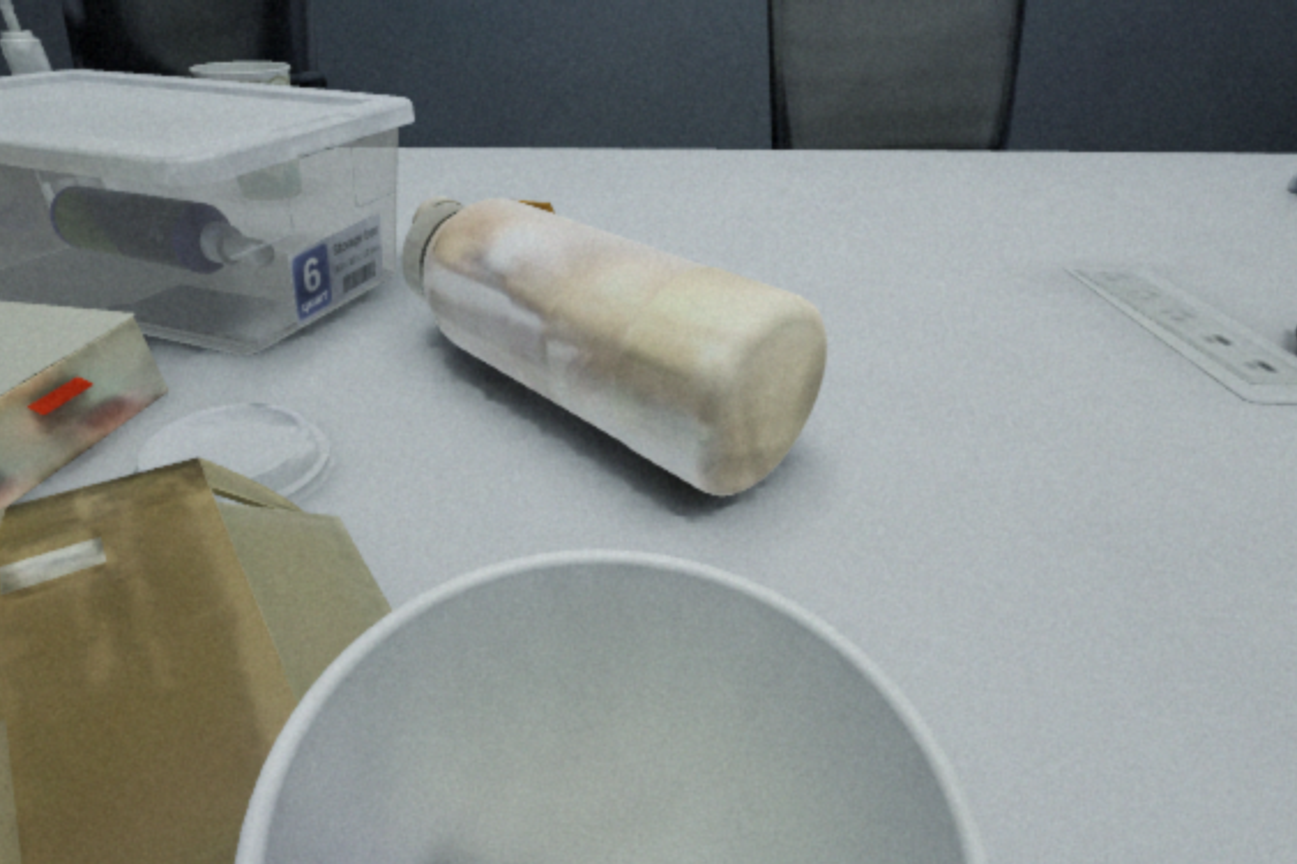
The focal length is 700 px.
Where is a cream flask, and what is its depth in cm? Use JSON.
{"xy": [636, 332], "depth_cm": 28.8}
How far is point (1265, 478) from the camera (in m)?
0.339
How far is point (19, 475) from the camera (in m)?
0.313
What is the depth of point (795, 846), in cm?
12.2
